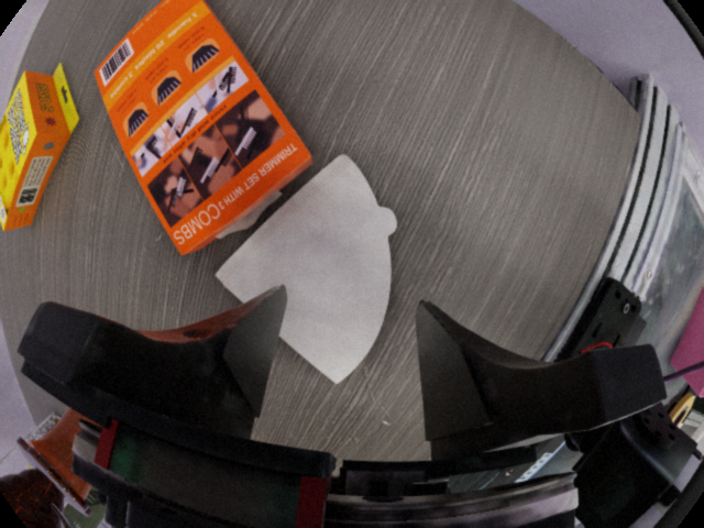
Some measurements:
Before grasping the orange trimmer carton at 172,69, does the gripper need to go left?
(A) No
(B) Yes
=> B
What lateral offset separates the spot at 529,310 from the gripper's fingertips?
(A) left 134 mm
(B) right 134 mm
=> B
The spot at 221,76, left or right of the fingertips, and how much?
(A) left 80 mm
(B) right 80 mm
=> A
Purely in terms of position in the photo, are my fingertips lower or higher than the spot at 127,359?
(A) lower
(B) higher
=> B
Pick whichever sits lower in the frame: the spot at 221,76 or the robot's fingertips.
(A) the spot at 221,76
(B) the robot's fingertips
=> B
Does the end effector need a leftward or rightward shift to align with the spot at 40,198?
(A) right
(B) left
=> B
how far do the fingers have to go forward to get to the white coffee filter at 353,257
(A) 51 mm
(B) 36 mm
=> B
